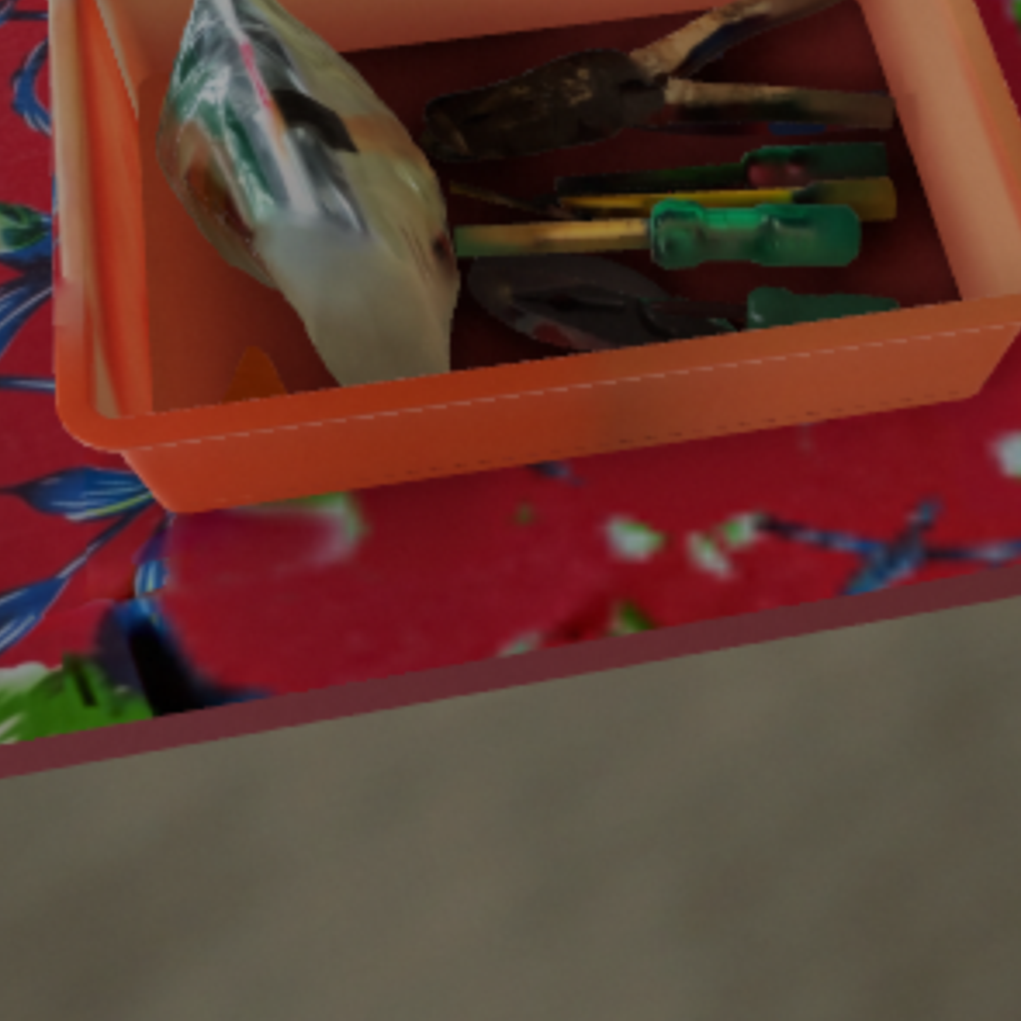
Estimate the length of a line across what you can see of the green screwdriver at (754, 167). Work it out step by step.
True size ≈ 11.2 cm
Opposite edges: (554, 177), (888, 162)
Apparent size = √((888 - 554)² + (177 - 162)²) = 334 px
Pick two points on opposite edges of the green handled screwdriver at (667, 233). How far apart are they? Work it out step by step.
True size ≈ 13.0 cm
Opposite edges: (454, 233), (861, 233)
Apparent size = 861 - 454 = 407 px
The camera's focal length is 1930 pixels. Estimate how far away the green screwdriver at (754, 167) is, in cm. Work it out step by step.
Depth = focal length × true size / apparent size = 1930 × 11.2 / 334 = 64.7 cm
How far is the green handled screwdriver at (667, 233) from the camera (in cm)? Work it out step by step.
Depth = focal length × true size / apparent size = 1930 × 13.0 / 407 = 61.6 cm
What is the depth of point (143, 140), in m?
0.652
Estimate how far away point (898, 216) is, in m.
0.651
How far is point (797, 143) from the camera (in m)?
0.667
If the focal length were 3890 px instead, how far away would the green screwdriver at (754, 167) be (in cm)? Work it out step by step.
Depth = focal length × true size / apparent size = 3890 × 11.2 / 334 = 130.4 cm
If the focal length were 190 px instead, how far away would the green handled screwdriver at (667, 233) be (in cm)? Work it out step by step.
Depth = focal length × true size / apparent size = 190 × 13.0 / 407 = 6.1 cm
